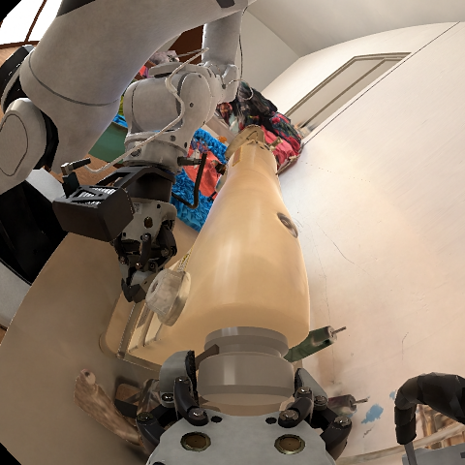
Say whether the sewing machine stitch dial at 162,297 is left of the gripper. Yes or no?
yes
how far forward must the claw go to be level with the sewing machine stitch dial at 162,297
I need it in cm.
0.5 centimeters
